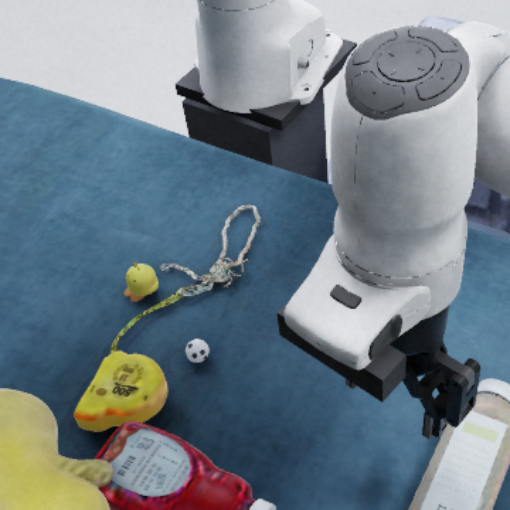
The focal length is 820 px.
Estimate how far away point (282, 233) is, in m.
0.940
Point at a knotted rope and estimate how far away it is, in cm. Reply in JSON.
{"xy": [218, 276], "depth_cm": 88.1}
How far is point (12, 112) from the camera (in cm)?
109.3
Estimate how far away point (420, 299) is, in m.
0.523
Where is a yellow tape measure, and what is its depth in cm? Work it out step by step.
Location: (128, 377)
Edge pixels: (105, 430), (148, 357)
Apparent size = sqrt((148 - 105)**2 + (430 - 357)**2) = 85 px
True size ~ 7.6 cm
Depth = focal length * true size / apparent size = 820 * 7.6 / 85 = 73.3 cm
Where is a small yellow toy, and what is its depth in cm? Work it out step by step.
Location: (136, 276)
Edge pixels: (140, 300), (143, 263)
Apparent size = sqrt((143 - 140)**2 + (300 - 263)**2) = 37 px
True size ~ 4.0 cm
Depth = focal length * true size / apparent size = 820 * 4.0 / 37 = 88.6 cm
